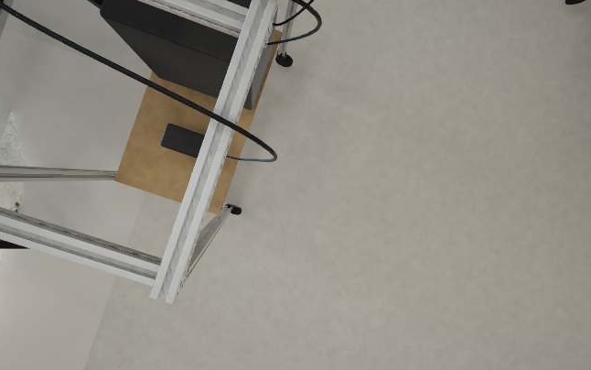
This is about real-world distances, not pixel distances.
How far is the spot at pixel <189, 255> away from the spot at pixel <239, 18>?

21.3 cm

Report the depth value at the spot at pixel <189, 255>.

24.7 cm

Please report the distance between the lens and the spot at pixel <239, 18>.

27.3 cm

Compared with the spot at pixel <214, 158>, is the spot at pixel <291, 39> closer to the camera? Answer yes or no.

no

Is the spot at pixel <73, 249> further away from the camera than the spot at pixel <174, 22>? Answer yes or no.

no

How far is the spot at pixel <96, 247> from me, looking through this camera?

25.4 cm

